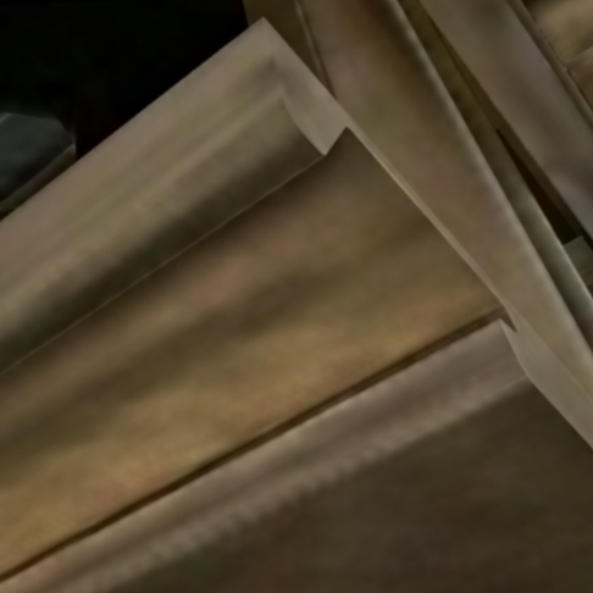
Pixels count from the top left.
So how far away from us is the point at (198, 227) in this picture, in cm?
7.1
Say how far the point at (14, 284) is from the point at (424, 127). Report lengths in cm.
14.9
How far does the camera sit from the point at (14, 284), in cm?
7.7
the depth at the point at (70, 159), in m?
0.529
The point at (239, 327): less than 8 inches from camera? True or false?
True
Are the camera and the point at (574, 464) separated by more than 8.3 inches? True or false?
False
